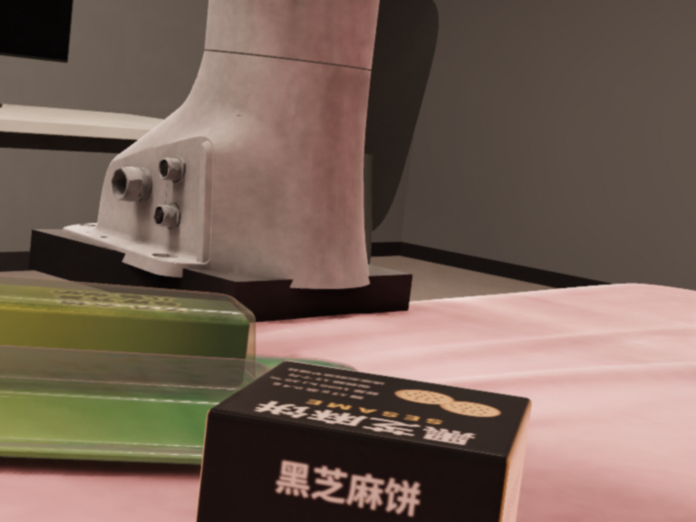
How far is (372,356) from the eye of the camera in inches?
28.76

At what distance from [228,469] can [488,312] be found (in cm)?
60.0

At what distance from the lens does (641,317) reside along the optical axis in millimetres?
1007

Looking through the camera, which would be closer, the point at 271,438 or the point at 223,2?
the point at 271,438

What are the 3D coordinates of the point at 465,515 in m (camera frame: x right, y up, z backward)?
(0.031, -0.067, -0.347)

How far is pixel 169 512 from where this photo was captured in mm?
431

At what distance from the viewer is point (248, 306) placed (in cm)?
78.8

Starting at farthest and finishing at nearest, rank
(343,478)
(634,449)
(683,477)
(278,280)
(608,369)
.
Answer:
1. (278,280)
2. (608,369)
3. (634,449)
4. (683,477)
5. (343,478)

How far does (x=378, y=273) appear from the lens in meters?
0.889

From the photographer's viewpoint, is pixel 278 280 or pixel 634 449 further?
pixel 278 280

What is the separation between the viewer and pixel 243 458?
0.358 metres

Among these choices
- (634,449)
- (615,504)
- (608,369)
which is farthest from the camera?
(608,369)

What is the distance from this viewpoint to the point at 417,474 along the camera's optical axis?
1.143ft

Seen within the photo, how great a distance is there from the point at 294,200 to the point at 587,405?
0.791 feet

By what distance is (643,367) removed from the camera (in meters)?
0.765

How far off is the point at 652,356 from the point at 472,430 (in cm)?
49.6

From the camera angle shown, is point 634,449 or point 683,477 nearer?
point 683,477

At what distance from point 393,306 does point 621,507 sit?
1.344 ft

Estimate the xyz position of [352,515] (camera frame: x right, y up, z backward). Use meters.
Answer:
(0.001, -0.068, -0.353)

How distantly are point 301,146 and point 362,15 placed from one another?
0.092 m

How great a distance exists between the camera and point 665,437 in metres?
0.621

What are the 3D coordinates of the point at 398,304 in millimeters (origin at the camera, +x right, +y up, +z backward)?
(34, -29, -899)
